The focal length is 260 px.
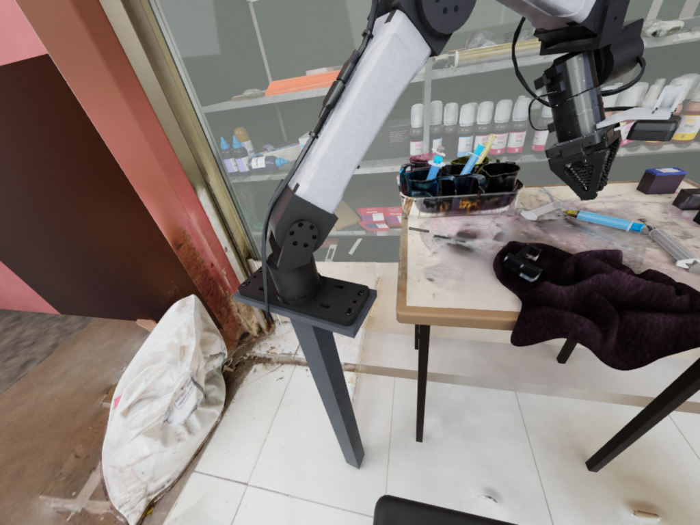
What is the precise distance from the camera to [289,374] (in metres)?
1.054

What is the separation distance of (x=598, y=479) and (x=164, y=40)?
154.6cm

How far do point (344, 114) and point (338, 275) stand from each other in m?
0.697

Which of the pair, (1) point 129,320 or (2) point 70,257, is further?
(1) point 129,320

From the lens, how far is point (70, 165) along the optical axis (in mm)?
876

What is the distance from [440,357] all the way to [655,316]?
74.6 cm

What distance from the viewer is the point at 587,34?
0.335m

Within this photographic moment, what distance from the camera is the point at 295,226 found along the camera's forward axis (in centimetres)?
29.3

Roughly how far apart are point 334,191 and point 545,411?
987mm

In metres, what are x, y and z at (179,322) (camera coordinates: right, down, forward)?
(-0.550, 0.193, 0.850)

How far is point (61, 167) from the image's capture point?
889 millimetres

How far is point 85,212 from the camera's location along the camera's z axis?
998mm

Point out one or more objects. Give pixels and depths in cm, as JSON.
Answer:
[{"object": "ink cartridge", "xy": [653, 182], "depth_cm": 48.3}, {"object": "dark purple cloth", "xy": [611, 310], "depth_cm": 28.4}, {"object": "white sack", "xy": [189, 351], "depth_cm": 81.9}, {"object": "black cup", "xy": [464, 186], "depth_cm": 50.2}, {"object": "blue syringe", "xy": [593, 217], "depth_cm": 44.2}, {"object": "black tray", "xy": [441, 209], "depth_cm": 51.7}]

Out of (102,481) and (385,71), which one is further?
(102,481)

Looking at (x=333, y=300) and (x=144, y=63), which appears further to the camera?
(x=144, y=63)

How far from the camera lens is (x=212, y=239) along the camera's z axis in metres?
0.856

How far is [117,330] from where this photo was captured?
1.398 m

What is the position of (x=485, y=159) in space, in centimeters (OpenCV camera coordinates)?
(28.6, -21.7, 55.6)
